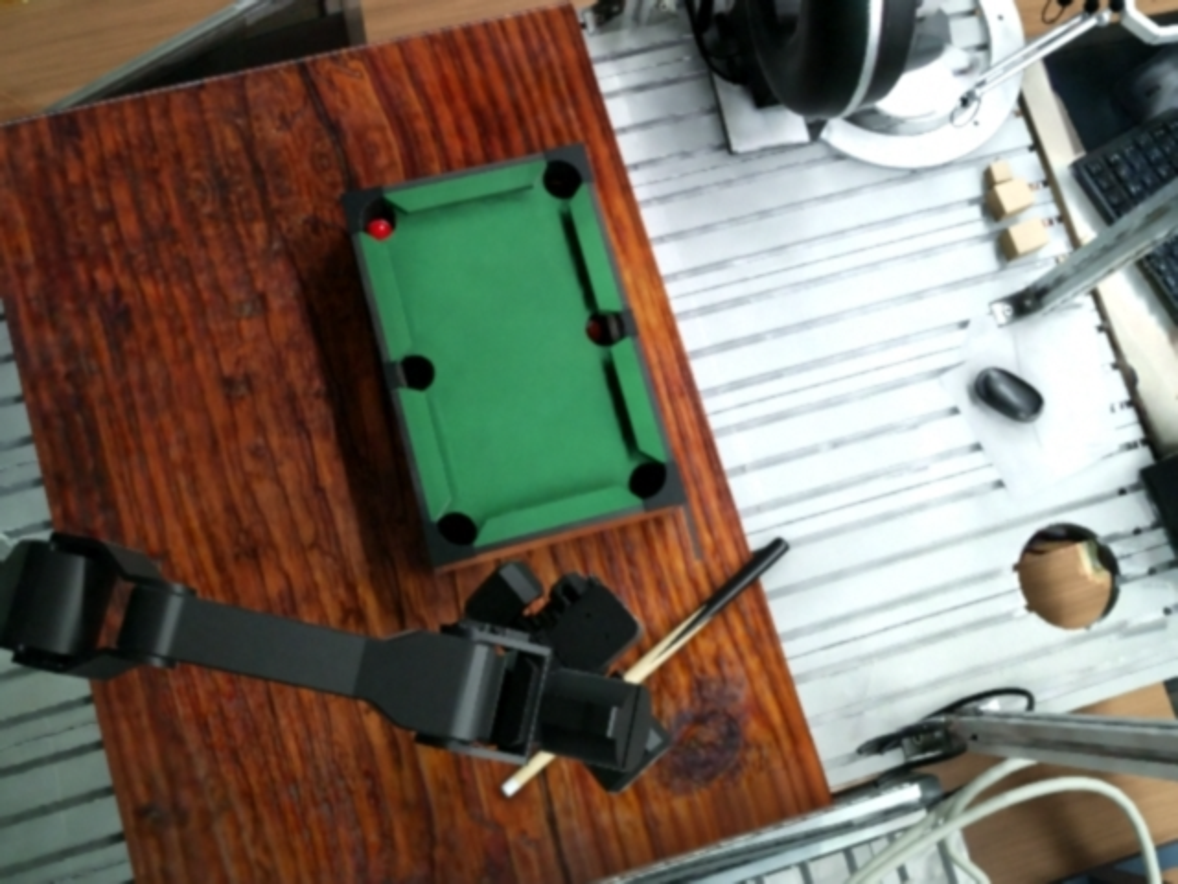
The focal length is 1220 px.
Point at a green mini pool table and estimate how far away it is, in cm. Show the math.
Position in the image: (523, 411)
Endpoints: (468, 167), (562, 541)
Size in the image = √((562 - 468)² + (541 - 167)²) = 386 px
Real size ≈ 35.3 cm
Distance from the camera = focal length · real size / size in the image = 1220 · 35.3 / 386 = 111.6 cm
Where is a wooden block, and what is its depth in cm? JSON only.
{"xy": [1020, 247], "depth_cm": 120.4}
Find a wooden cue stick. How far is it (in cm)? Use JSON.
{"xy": [637, 673], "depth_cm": 109.7}
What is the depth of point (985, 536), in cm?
116.9
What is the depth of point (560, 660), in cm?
87.8
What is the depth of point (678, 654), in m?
1.12
